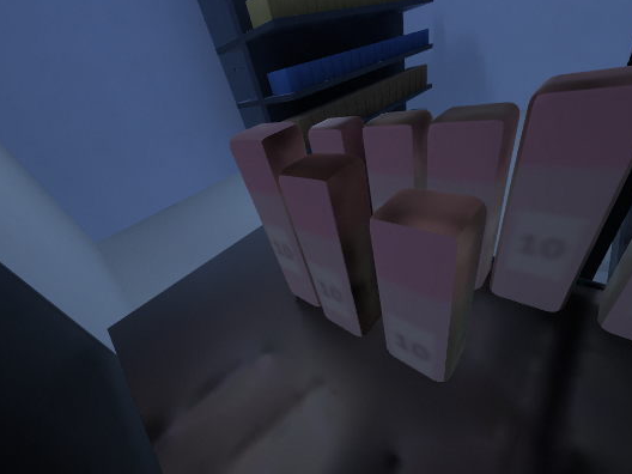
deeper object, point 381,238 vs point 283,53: point 283,53
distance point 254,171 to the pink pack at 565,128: 0.18 m
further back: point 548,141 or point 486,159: point 486,159
